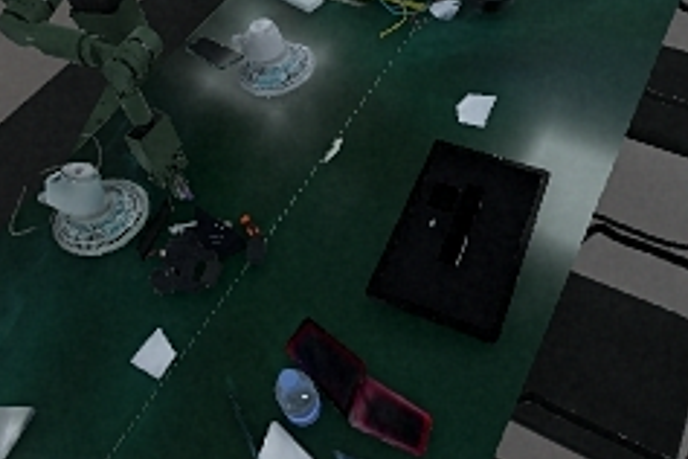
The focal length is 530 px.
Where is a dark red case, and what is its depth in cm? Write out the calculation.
Pixel: (378, 411)
Edge pixels: (354, 398), (429, 435)
Span in the image = √((429 - 354)² + (435 - 398)²) = 84 px
Physical span ≈ 15.5 cm
Distance = focal length × physical span / span in the image = 530 × 15.5 / 84 = 97.8 cm
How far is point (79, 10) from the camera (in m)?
1.499
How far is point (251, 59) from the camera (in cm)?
143.2
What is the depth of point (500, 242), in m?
1.174
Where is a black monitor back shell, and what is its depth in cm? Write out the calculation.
Pixel: (445, 257)
Edge pixels: (409, 217), (516, 253)
Span in the image = √((516 - 409)² + (253 - 217)²) = 113 px
Physical span ≈ 24.6 cm
Distance = focal length × physical span / span in the image = 530 × 24.6 / 113 = 115.4 cm
